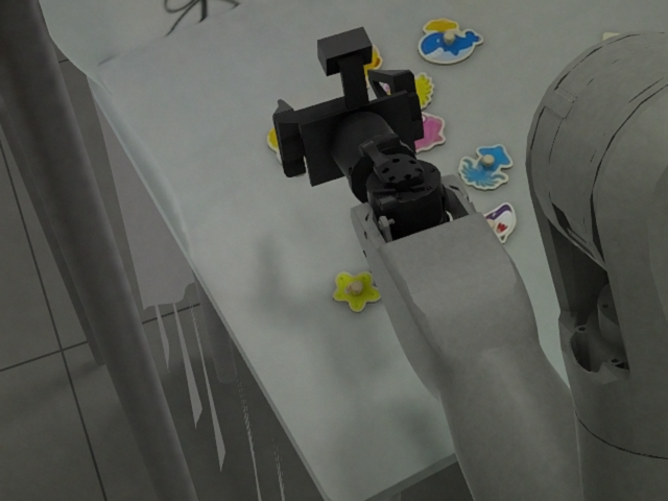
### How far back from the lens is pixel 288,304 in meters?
1.30 m.

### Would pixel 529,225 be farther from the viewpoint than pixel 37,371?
No.

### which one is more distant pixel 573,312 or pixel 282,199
Pixel 282,199.

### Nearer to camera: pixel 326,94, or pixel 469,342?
Pixel 469,342.

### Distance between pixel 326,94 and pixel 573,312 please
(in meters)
0.76 m.

